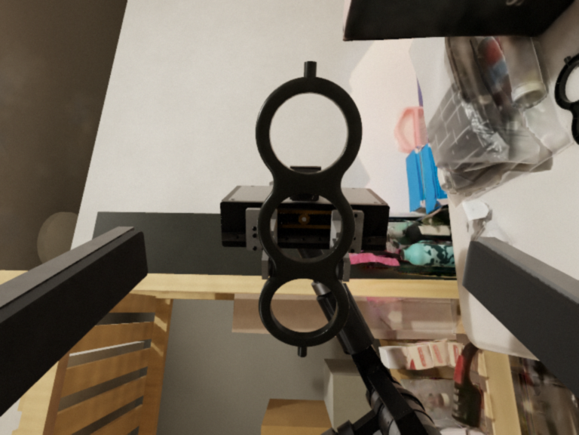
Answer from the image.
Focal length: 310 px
Question: Guess how far the teal patterned bottle at (421,258) is from the lens.
A. 11.3 cm B. 87.2 cm C. 44.1 cm D. 22.3 cm
Answer: B.

Question: Quick sanity check: the clear packaging at (522,73) more than 80 cm out from the camera?
A. Yes B. No
Answer: B.

Question: Out of the white bracket at (475,226) and the crumpled plastic bag at (477,115), which is closer in?
A. the crumpled plastic bag B. the white bracket
Answer: A.

Question: i need the depth for the spot at pixel (507,250)
A. 7.0 cm B. 14.9 cm
Answer: A.

Question: Please tell me the depth of the spot at pixel (255,202) as seen from the camera.
A. 28.1 cm B. 51.0 cm
Answer: A.

Question: What's the depth of the spot at pixel (13,313) in this frame?
A. 4.4 cm B. 7.1 cm
Answer: A.

Question: Which sits in front relative to the camera, the spot at pixel (449,123) or the spot at pixel (384,421)?
A. the spot at pixel (384,421) B. the spot at pixel (449,123)
Answer: A.

Question: Given the spot at pixel (281,97) and the spot at pixel (483,90), return the one farther from the camera.
A. the spot at pixel (483,90) B. the spot at pixel (281,97)
Answer: A.

